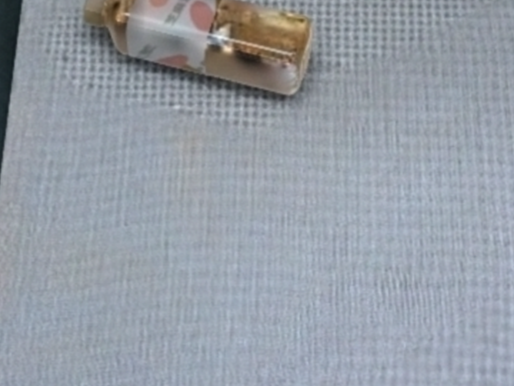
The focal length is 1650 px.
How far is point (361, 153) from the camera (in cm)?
129.0
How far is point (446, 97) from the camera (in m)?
1.32
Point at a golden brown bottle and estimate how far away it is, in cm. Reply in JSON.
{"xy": [227, 42], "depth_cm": 128.7}
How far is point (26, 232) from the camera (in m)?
1.25
